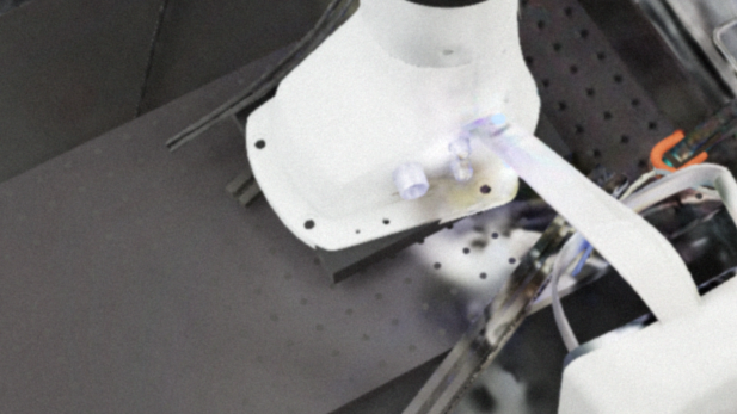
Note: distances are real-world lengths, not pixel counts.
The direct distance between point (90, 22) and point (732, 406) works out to 0.6 meters.
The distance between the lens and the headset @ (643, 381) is 1.4 meters.
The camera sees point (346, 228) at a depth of 1.5 meters.
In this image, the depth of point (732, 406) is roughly 1.5 meters.
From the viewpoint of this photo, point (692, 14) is 1.8 meters away.
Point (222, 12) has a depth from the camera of 1.7 meters.
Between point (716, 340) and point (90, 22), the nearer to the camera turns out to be point (716, 340).
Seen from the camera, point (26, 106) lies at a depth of 1.7 meters.
